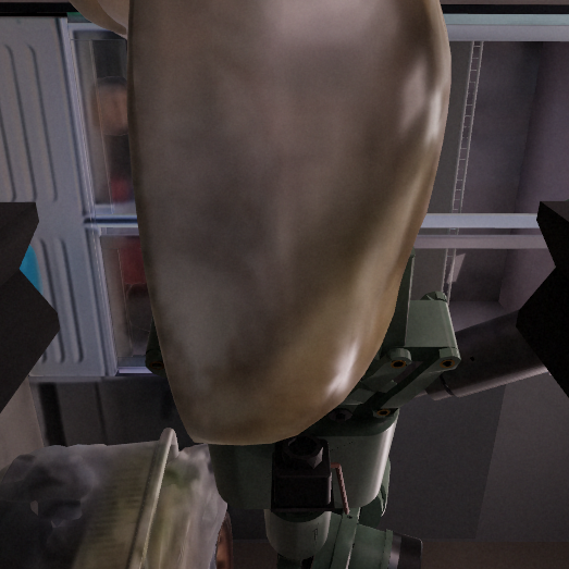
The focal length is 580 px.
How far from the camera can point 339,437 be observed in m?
0.268

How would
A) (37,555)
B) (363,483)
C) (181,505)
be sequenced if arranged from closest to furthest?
1. (363,483)
2. (37,555)
3. (181,505)

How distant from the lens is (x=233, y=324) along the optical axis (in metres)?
0.106

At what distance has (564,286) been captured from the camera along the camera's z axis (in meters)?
0.085

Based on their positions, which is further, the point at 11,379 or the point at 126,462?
the point at 126,462

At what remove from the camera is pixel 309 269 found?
0.346ft

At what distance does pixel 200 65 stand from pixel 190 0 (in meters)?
0.011

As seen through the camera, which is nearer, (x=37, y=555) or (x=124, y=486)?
(x=37, y=555)

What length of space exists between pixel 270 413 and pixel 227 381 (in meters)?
0.015

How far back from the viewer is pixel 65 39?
1.645m

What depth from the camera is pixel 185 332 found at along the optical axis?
0.353 ft

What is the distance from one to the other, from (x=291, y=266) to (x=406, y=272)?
9.8cm

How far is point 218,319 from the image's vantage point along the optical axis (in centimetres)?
10.6

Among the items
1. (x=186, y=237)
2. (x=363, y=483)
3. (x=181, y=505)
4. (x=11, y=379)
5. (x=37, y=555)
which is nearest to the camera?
(x=11, y=379)

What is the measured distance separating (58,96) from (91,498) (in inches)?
49.23

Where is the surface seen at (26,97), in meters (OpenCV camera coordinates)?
(-0.755, -0.548, 1.703)

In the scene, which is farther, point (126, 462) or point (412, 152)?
point (126, 462)

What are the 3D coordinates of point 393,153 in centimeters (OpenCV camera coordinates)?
(2.0, -2.4, 10.6)

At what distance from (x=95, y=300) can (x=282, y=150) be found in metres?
1.989

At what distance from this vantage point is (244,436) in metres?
0.129

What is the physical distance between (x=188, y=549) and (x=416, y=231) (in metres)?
0.866

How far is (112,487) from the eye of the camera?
91.0 cm

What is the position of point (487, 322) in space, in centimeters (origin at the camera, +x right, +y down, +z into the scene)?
(22.8, 4.3, 64.2)
